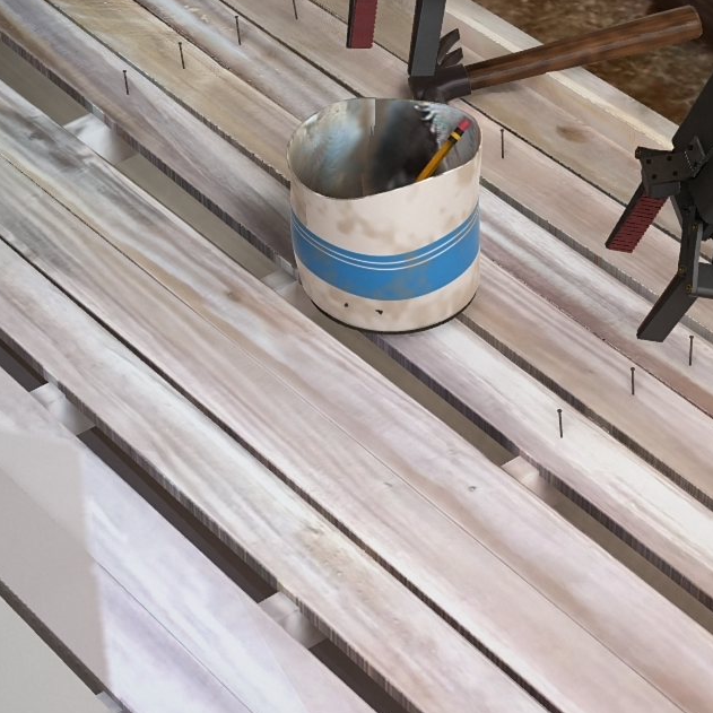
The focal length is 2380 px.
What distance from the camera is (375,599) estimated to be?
1.802 metres

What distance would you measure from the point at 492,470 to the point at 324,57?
2.061 feet

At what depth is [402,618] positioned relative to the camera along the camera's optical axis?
5.861 ft

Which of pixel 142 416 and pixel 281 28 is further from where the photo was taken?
pixel 281 28

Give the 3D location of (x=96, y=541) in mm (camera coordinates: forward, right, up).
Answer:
(1860, -203, -145)

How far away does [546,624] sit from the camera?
1780 millimetres

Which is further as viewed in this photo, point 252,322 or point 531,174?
point 531,174

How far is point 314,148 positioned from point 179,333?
19.8 centimetres

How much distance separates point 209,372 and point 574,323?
12.51 inches

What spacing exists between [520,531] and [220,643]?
25.5 cm

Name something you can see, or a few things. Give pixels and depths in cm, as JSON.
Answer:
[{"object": "wooden plank", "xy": [377, 612], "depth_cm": 179.1}]

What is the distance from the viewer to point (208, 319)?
6.784ft

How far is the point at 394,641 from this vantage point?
176.9cm

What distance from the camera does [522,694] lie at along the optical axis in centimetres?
172.6

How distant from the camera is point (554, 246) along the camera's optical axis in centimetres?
214.0

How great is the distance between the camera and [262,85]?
2347 millimetres

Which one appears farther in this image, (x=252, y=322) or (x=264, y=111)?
(x=264, y=111)

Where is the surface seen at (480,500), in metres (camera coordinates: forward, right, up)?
(1.886, 0.098, -0.114)
